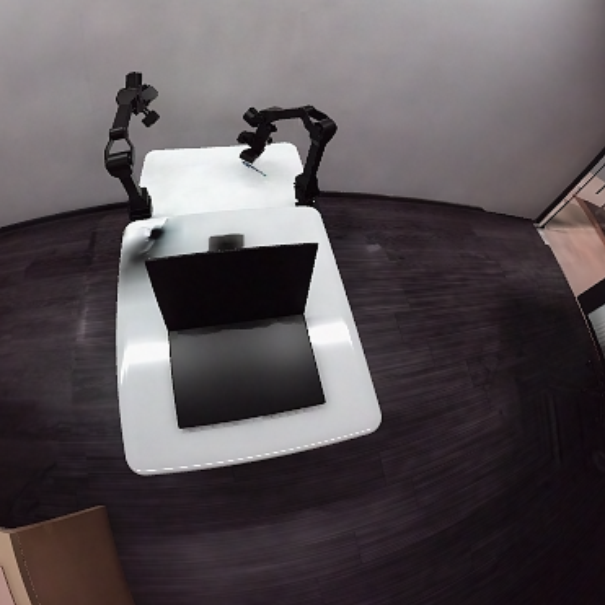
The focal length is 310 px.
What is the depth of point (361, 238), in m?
2.060
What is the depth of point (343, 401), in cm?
80.1
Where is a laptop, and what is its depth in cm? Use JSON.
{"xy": [256, 322], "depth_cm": 82.0}
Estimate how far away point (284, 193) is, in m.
1.187
